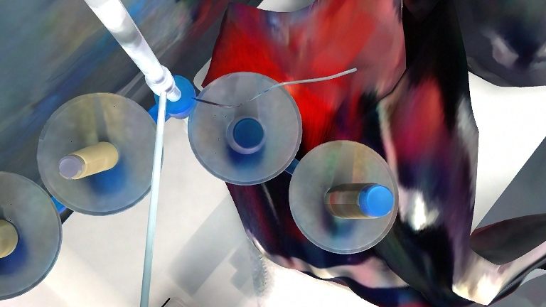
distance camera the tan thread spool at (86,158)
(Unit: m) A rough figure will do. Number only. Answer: 0.39
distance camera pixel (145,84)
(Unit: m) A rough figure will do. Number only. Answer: 0.74
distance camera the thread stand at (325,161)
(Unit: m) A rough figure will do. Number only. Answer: 0.53
